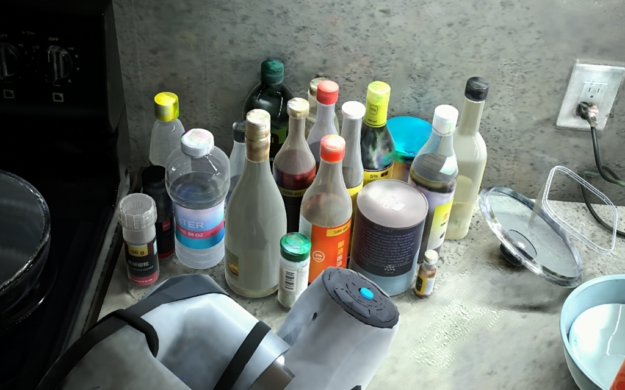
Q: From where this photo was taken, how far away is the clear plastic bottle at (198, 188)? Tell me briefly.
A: About 107.8 centimeters from the camera.
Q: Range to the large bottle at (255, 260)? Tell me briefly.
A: The large bottle at (255, 260) sits about 110.4 centimeters away.
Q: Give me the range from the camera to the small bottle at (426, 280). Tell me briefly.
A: About 115.2 centimeters.
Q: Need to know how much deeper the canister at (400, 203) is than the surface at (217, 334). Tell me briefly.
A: 52.7 centimeters behind.
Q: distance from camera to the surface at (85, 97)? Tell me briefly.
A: That's 110.4 centimeters.
